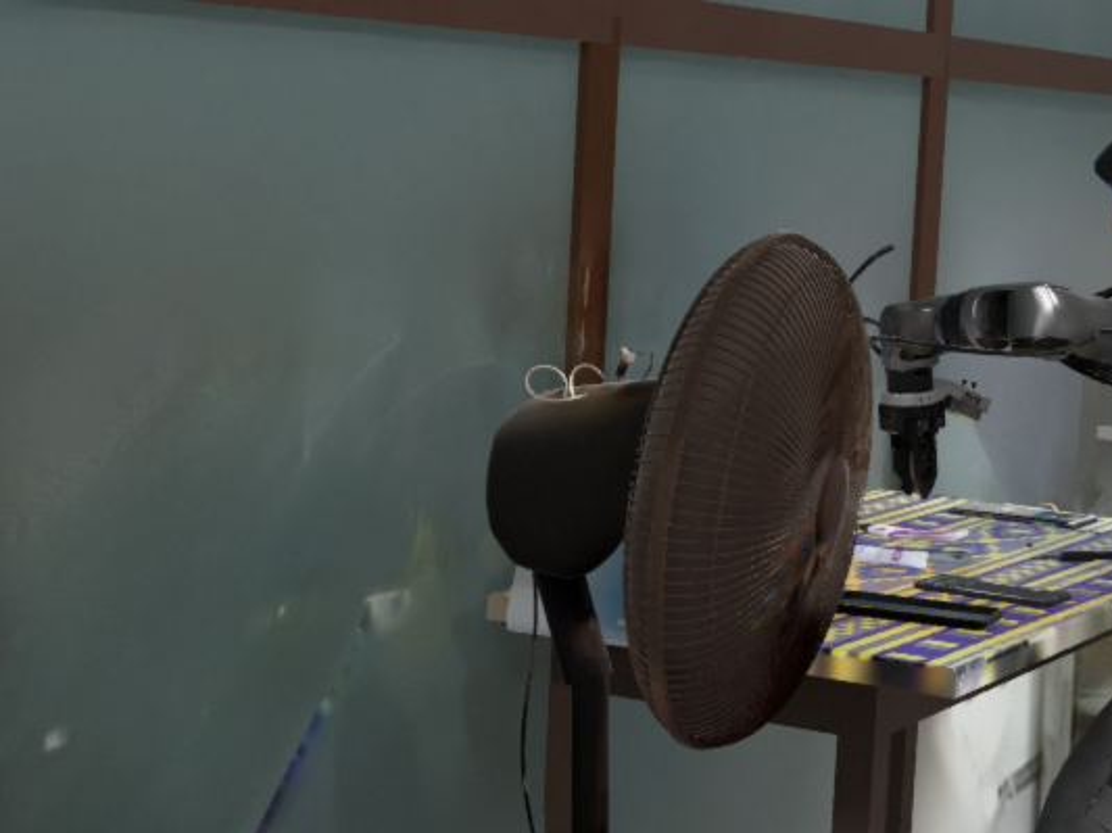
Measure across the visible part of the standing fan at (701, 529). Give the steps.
True span ≈ 30.3 cm
Endpoints: (534, 575), (867, 485)
Span in the image = √((867 - 534)² + (575 - 485)²) = 345 px
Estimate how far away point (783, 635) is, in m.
2.128
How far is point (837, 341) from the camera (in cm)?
214.9
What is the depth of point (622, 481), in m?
2.190
